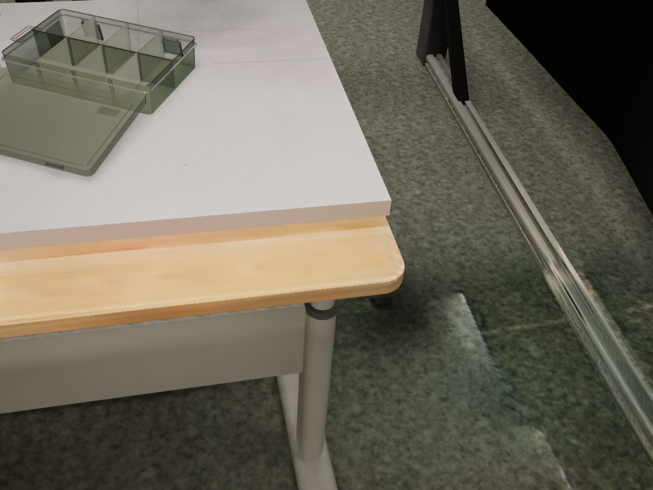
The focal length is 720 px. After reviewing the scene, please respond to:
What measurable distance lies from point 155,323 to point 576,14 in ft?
4.38

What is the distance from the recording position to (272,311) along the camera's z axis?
0.95 metres

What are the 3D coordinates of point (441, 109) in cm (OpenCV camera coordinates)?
(32.3, -38.2, 204.0)

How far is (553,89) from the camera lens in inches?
84.97

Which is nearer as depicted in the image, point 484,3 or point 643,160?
point 643,160

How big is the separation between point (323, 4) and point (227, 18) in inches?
60.66

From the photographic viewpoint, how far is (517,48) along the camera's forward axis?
2332mm

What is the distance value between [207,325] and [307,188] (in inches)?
10.87

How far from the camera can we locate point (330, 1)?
250.7cm

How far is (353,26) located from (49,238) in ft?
6.09

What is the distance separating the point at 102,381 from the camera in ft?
3.19

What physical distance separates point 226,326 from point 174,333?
2.65 inches

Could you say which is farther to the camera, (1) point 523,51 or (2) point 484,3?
(2) point 484,3

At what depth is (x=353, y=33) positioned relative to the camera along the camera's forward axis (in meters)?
2.35

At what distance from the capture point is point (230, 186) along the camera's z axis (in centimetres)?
76.1

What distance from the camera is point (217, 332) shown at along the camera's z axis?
3.129 ft

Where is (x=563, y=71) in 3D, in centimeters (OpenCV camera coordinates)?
(60.9, -44.5, 185.7)

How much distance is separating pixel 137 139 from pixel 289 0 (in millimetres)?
407

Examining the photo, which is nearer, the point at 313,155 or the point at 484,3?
the point at 313,155

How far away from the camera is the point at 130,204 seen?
0.73m

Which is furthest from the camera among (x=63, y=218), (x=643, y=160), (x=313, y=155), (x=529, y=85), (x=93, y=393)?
(x=529, y=85)

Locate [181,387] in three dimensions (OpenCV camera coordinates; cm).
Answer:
(-20.4, 20.1, 101.9)

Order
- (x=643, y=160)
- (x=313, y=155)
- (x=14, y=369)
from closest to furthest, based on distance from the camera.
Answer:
(x=313, y=155) < (x=14, y=369) < (x=643, y=160)
